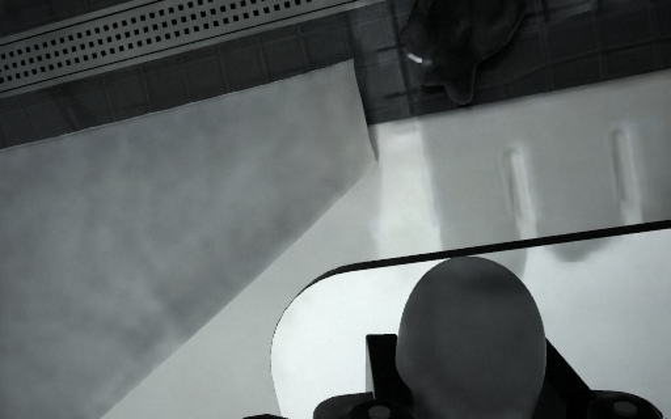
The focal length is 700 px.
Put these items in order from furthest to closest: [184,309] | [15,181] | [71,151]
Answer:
[184,309]
[71,151]
[15,181]

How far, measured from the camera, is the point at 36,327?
0.252 metres

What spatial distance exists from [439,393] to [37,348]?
0.569ft

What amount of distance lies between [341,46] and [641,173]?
1.127 ft

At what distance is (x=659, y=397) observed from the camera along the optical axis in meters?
0.289

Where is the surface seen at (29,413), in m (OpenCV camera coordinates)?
(-0.105, 0.070, 0.242)

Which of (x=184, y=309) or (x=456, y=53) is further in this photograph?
(x=456, y=53)

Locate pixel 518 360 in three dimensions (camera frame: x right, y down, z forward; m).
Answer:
(0.036, 0.030, 0.140)

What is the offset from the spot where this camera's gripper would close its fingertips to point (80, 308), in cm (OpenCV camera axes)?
(-12.7, -0.1, 10.5)

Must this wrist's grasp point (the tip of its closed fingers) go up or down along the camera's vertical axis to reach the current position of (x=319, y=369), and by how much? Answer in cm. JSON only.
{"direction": "down", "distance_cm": 3.5}

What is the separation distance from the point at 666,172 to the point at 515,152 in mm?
150

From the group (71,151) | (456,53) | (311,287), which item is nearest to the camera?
(71,151)

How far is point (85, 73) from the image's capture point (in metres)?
0.858

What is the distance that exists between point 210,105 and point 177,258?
102 millimetres

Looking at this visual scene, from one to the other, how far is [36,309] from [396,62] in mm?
576

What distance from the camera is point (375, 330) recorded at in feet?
1.038

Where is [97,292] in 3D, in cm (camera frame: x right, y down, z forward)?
(-9.7, 3.4, 28.6)

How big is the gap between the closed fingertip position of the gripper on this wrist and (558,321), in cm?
13.9

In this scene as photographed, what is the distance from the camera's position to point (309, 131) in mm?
562

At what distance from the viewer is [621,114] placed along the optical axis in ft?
2.345

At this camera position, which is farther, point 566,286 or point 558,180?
point 558,180

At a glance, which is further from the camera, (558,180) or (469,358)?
(558,180)

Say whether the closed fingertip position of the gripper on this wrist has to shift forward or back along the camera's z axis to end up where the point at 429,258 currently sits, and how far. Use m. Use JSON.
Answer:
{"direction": "forward", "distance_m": 0.135}

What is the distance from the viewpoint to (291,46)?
2.592 feet

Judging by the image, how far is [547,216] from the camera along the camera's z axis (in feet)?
2.493

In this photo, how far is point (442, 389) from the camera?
13.4 cm

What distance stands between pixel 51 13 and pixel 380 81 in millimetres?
414
